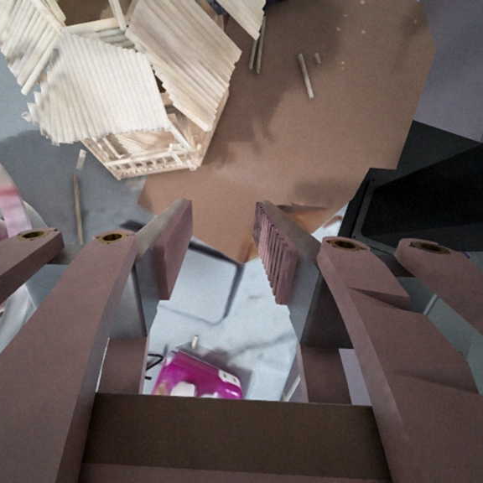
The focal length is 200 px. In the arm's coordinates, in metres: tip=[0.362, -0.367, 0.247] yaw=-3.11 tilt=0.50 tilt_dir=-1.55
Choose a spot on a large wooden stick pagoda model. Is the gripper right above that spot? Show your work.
Large wooden stick pagoda model: at (143, 75)
Going straight down, the gripper lands at: (220, 239)
Error right in the image ≈ -0.060 m
Error up in the image ≈ 0.107 m
Image right, in the arm's axes = (cos(yaw), sin(yaw)) = (cos(-3.11), sin(-3.11)) = (-1.000, -0.032)
Image up, in the arm's axes = (-sin(yaw), cos(yaw)) = (0.032, -1.000)
Move = error right × image right + error up × image up = -0.060 × (-1.000, -0.032) + 0.107 × (0.032, -1.000) = (0.063, -0.105) m
New position = tip + move = (0.362, -0.367) + (0.063, -0.105) = (0.425, -0.472) m
Distance to move = √(0.063² + (-0.105)²) = 0.122 m
Lined up (within 0.02 m)? 0.122 ≥ 0.02, so no
